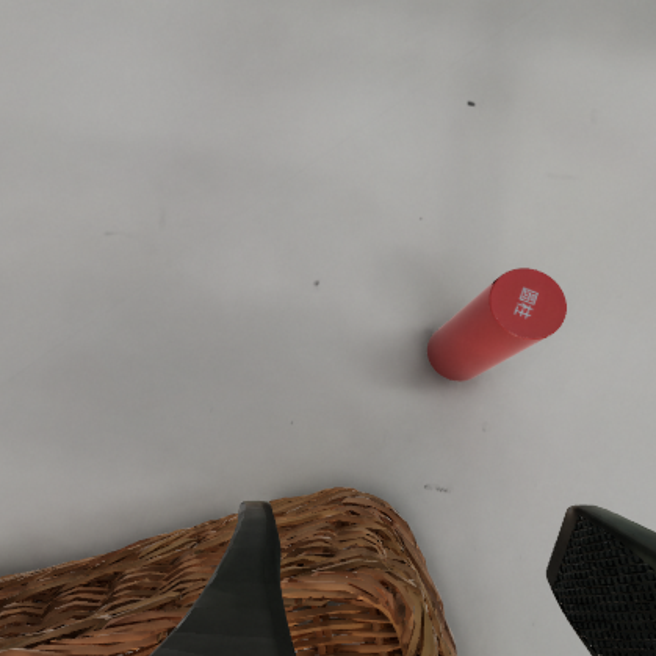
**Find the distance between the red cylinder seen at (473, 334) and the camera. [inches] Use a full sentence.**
The red cylinder seen at (473, 334) lies at roughly 9.3 inches from the camera.

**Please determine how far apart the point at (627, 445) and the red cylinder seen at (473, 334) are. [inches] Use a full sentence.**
The estimated distance from the red cylinder seen at (473, 334) to the point at (627, 445) is 4.1 inches.

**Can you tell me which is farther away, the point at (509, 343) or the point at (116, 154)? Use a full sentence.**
Of the point at (509, 343) and the point at (116, 154), the more remote from the camera is the point at (116, 154).

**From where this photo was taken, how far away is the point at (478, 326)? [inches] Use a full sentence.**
From the viewpoint of this photo, the point at (478, 326) is 9.1 inches away.

